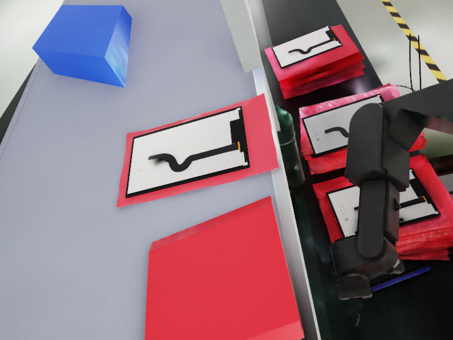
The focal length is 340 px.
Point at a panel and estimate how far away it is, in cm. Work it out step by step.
Location: (167, 152)
Opposite edges: (129, 165), (245, 136)
Apparent span = √((245 − 129)² + (165 − 136)²) = 120 px
Actual span ≈ 22.6 cm
Distance = focal length × actual span ÷ apparent span = 340 × 22.6 ÷ 120 = 64.0 cm
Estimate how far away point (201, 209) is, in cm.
55.1
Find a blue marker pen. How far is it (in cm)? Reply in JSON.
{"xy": [390, 283], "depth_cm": 81.4}
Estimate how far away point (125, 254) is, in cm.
54.8
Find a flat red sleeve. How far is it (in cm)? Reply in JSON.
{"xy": [262, 154], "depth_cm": 57.0}
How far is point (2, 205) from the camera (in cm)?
71.2
